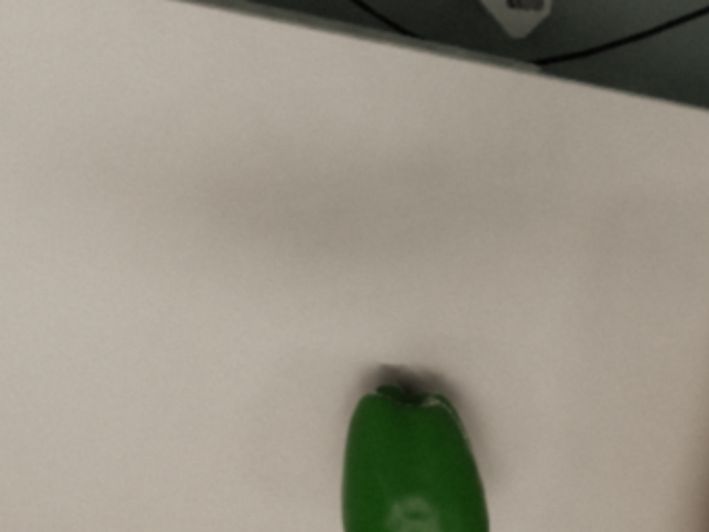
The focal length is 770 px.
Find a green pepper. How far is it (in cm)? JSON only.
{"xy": [400, 522], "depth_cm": 38.4}
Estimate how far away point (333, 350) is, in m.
0.43
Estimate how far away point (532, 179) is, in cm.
38.9
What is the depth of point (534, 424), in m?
0.46
